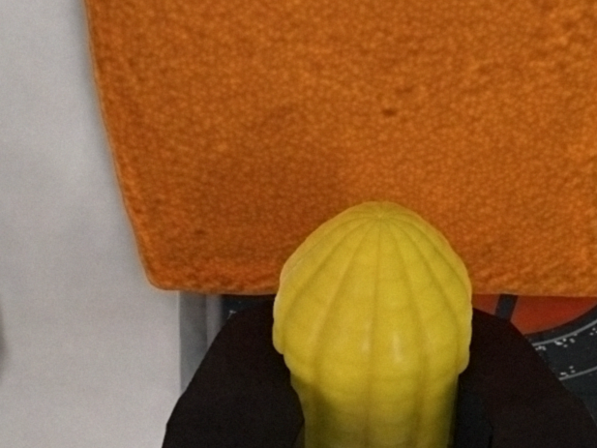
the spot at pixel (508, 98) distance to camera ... 16 cm
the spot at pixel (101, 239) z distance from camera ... 20 cm
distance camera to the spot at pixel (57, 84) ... 18 cm
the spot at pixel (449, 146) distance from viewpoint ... 17 cm
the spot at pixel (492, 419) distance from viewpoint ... 12 cm
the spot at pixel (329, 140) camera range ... 17 cm
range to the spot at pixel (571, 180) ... 17 cm
